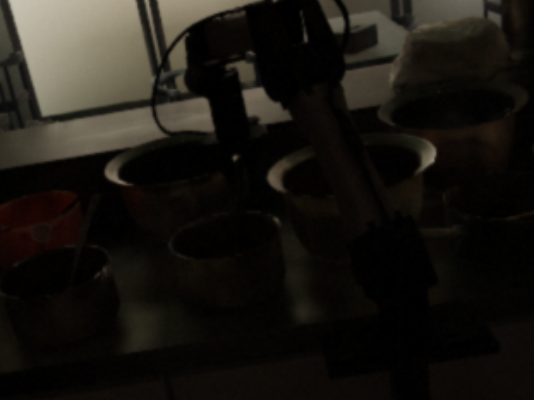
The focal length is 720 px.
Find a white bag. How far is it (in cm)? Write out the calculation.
Location: (418, 62)
Edge pixels: (393, 62), (508, 43)
Size in the image = √((508 − 393)² + (62 − 43)²) = 117 px
True size ≈ 22.8 cm
Distance from the camera = focal length × true size / size in the image = 720 × 22.8 / 117 = 140.3 cm
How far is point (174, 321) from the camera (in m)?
1.078
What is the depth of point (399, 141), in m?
1.206
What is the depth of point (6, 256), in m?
1.295
